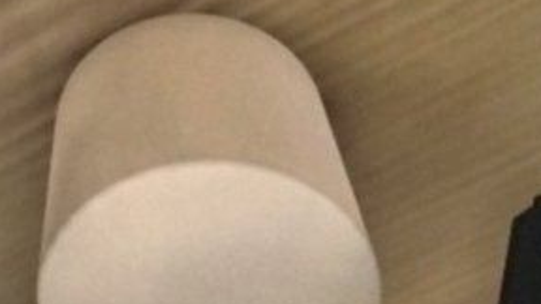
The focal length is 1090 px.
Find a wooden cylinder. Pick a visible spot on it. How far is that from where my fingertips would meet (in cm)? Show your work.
Where the fingertips would meet: at (205, 289), depth ≈ 9.2 cm
Wooden cylinder: at (220, 284), depth ≈ 9.1 cm
Ahead = object depth − fingertip depth = 9.1 − 9.2 = -0.1 cm
Right of the fingertips ≈ 0.1 cm
Down from the fingertips ≈ -0.1 cm
Total distance = √(ahead² + right² + down²) = √((-0.1)² + 0.1² + (-0.1)²) = 0.2 cm
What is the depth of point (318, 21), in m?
0.11
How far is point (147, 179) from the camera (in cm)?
8.6
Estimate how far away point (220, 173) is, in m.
0.09
